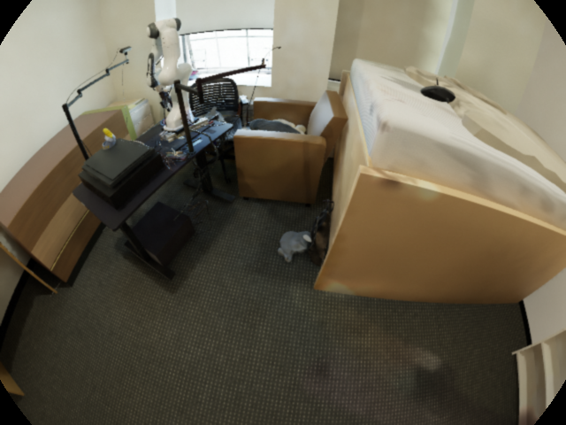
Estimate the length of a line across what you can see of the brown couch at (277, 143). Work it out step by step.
Actual size ~ 68.6 cm
Opposite edges: (233, 139), (331, 150)
Size in the image = sqrt((331 - 233)**2 + (150 - 139)**2) = 99 px
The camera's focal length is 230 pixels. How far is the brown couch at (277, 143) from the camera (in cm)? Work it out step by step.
Depth = focal length * actual size / size in the image = 230 * 68.6 / 99 = 159.4 cm
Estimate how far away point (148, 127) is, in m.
2.197
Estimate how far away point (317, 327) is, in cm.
124.4
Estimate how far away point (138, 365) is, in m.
0.958
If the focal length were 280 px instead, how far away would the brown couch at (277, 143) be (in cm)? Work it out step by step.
Depth = focal length * actual size / size in the image = 280 * 68.6 / 99 = 194.0 cm
